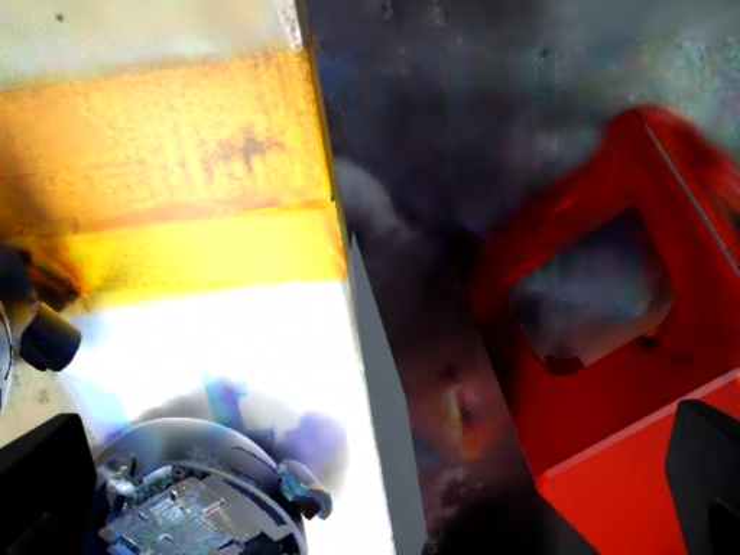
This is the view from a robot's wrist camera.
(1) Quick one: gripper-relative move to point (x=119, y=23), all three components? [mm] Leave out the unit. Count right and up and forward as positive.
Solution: [-75, 32, 143]
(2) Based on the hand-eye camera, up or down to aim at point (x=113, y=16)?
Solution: up
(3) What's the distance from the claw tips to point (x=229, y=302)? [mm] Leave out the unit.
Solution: 168
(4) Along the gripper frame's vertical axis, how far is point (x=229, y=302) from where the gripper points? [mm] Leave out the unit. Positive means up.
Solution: -67
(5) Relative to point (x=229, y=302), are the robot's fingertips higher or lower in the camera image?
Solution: lower
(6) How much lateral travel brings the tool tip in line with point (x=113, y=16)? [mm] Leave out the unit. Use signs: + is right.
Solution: -76
